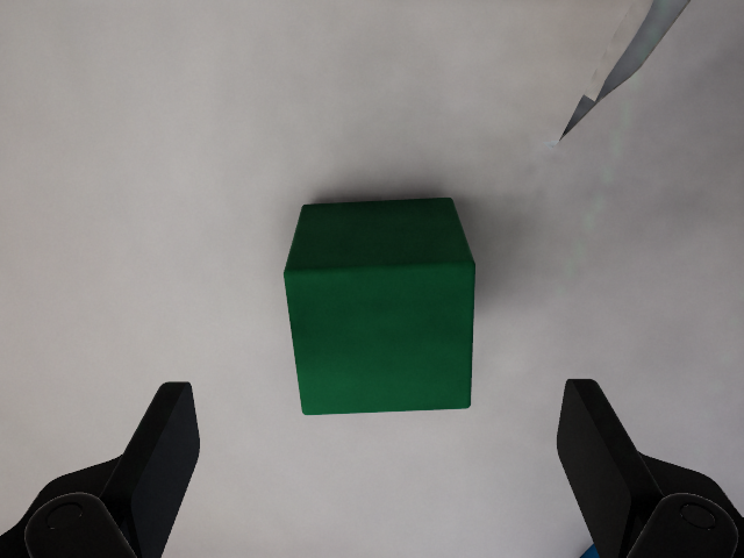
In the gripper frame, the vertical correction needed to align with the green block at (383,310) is 1.3 centimetres up.
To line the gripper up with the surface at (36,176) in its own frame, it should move 11.2 centimetres left and 3.5 centimetres up.
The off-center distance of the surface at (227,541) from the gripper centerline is 6.6 centimetres left.
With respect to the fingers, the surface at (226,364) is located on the left.
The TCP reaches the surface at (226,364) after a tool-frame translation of 5.7 centimetres left, 3.8 centimetres down and 6.5 centimetres forward.
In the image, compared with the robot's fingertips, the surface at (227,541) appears lower.
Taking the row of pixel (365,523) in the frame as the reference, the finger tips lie above it.
